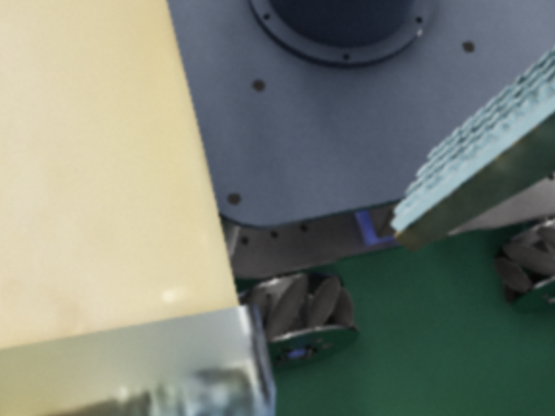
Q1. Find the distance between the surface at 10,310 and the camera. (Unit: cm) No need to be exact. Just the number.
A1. 54

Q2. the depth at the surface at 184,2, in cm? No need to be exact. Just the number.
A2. 118

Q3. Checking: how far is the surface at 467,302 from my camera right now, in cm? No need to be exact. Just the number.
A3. 138

